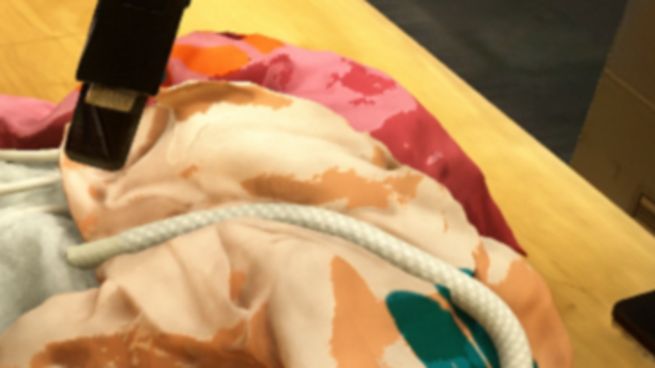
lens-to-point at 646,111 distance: 58 inches
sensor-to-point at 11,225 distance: 30 inches
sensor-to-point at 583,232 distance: 38 inches
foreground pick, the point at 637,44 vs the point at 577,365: the point at 577,365
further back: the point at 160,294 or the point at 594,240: the point at 594,240
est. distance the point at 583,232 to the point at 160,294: 13 inches
